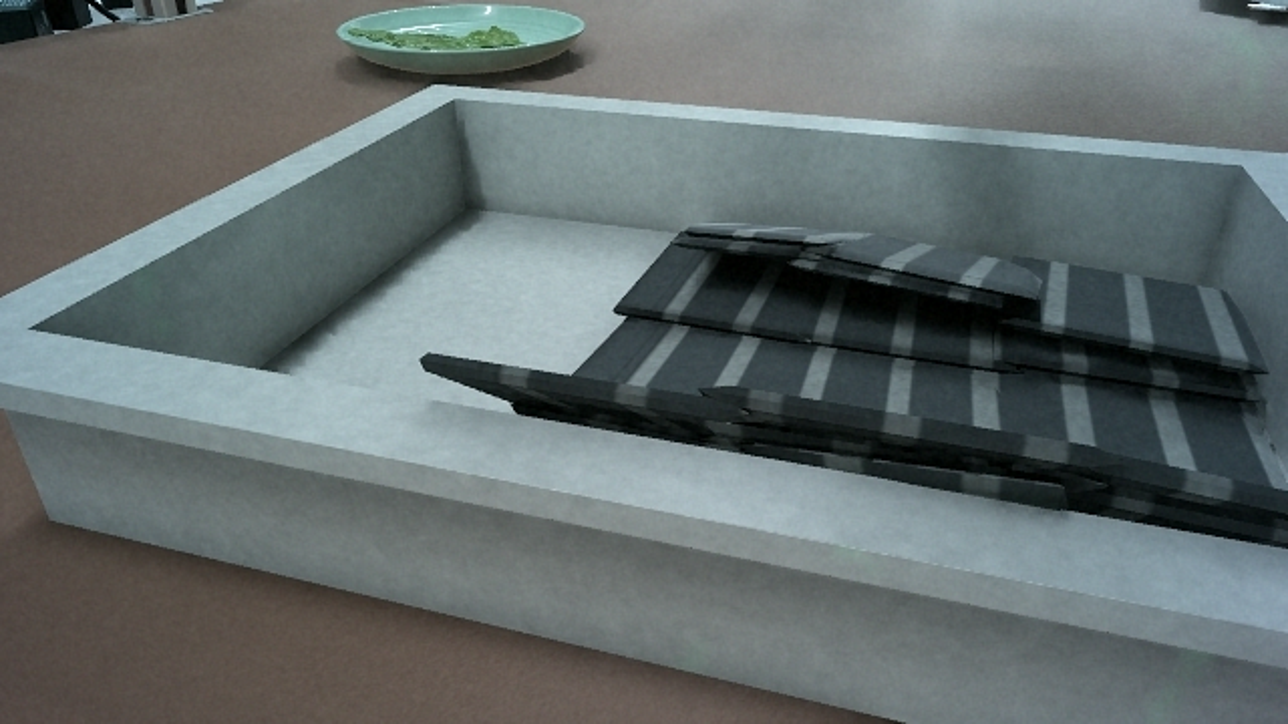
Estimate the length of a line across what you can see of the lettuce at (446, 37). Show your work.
Physical span ≈ 11.4 cm
Edge pixels: (368, 39), (516, 37)
Apparent span = √((516 − 368)² + (39 − 37)²) = 148 px
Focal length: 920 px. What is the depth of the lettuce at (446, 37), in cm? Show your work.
Distance from the camera = focal length × physical span ÷ apparent span = 920 × 11.4 ÷ 148 = 70.9 cm
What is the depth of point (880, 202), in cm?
39.5
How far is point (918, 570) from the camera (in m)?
0.162
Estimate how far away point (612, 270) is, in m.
0.394
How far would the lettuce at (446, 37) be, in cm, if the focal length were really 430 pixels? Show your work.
Distance from the camera = focal length × physical span ÷ apparent span = 430 × 11.4 ÷ 148 = 33.1 cm
